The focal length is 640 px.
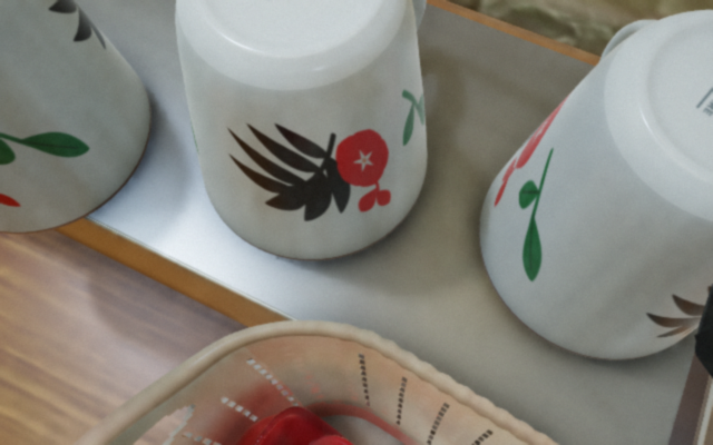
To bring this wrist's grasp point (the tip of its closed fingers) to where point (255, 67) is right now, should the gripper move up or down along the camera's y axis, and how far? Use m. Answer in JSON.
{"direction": "up", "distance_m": 0.040}

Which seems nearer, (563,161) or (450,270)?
(563,161)

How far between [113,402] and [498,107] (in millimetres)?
214

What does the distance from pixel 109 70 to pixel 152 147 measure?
36mm

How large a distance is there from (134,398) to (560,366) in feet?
0.43

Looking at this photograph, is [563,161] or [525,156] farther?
[525,156]

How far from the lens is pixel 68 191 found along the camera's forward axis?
0.21 m

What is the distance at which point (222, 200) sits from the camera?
20.8 centimetres

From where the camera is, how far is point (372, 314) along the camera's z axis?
0.708ft

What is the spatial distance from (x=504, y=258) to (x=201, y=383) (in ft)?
0.34

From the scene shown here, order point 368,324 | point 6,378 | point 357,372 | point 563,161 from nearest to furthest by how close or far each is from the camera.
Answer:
point 563,161, point 368,324, point 357,372, point 6,378

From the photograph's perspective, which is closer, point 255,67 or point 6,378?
point 255,67

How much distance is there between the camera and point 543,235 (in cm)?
17.7

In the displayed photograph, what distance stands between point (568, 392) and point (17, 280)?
0.858 ft

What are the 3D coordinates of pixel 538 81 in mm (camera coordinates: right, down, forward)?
(71, -55, 249)

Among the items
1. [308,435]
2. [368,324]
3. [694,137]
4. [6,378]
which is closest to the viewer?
[694,137]

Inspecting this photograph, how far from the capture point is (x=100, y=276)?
31.6cm

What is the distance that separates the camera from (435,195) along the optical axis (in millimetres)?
232

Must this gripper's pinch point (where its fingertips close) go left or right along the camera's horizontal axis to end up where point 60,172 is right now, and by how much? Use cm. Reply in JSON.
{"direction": "left", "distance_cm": 9.3}

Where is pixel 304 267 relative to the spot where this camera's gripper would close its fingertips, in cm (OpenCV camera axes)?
(-1.6, 1.1, 14.9)

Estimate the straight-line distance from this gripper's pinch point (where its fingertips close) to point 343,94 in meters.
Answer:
0.09

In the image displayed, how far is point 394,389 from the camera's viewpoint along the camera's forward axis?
0.23 m

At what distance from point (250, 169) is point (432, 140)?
87mm

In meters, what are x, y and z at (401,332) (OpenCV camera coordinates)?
(0.015, 0.037, 0.214)

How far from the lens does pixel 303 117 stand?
153mm

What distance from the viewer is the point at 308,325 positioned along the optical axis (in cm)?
18.9

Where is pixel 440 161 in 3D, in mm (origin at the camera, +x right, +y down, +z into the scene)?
(31, -22, 237)
